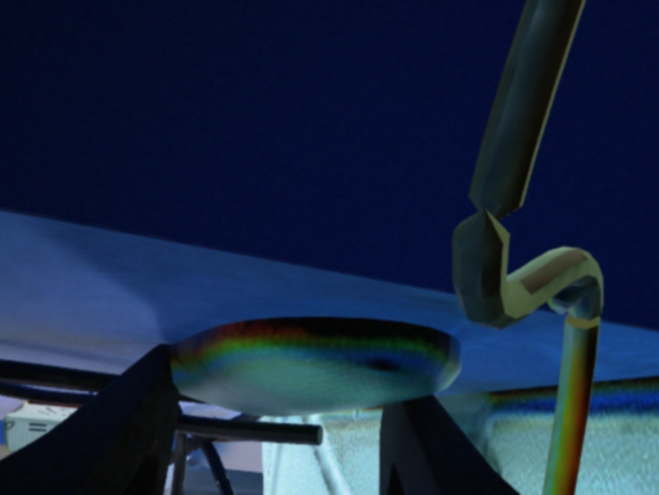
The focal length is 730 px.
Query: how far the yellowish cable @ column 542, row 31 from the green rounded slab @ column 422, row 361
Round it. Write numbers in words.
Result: four centimetres
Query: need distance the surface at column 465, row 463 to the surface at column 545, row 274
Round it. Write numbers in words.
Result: three centimetres
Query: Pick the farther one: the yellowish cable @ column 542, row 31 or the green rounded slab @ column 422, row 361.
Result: the green rounded slab
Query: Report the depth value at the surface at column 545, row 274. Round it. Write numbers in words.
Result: six centimetres
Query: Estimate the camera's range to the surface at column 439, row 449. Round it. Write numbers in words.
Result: eight centimetres
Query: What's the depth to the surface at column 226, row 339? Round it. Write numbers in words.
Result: eight centimetres
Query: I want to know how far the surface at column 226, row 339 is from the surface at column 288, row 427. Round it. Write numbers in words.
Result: six centimetres
